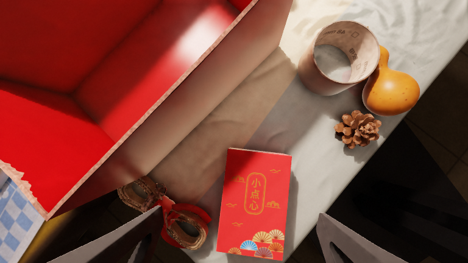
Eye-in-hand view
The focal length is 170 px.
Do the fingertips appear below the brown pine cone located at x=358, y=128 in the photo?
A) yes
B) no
A
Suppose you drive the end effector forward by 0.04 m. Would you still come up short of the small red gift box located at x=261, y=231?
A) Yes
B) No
A
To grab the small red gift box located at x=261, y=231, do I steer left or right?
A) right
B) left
A
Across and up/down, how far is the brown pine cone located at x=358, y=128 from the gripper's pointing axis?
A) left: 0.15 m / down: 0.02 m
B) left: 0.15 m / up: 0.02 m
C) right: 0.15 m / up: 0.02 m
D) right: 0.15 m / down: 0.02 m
C
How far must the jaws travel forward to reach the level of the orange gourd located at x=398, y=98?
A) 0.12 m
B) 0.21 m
A
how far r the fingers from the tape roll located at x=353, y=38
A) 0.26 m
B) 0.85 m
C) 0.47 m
A
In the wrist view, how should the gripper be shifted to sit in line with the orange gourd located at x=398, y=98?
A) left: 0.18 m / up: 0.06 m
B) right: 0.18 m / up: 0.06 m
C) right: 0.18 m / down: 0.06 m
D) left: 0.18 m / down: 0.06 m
B
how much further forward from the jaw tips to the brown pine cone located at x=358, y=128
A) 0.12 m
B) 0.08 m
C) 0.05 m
A
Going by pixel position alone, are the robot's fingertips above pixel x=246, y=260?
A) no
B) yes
B
